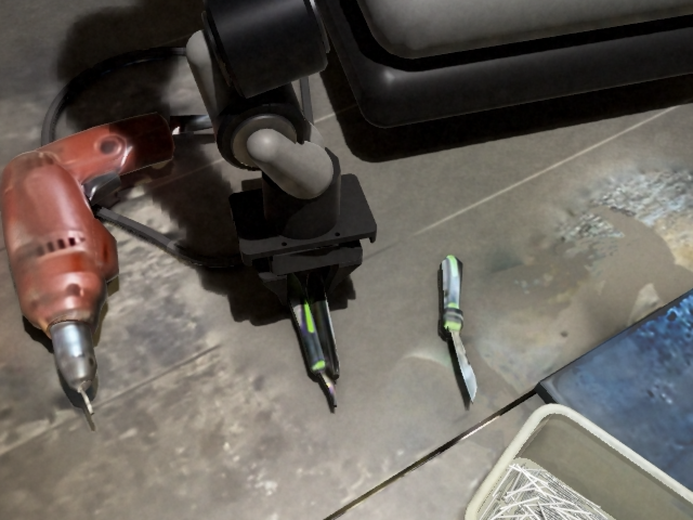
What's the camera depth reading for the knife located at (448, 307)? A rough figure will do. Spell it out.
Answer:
Sixty-four centimetres.
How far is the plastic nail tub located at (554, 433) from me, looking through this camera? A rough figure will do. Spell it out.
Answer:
Fifty-six centimetres.
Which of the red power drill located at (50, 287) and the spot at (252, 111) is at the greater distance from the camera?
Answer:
The red power drill located at (50, 287).
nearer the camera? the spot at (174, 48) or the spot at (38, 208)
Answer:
The spot at (38, 208).
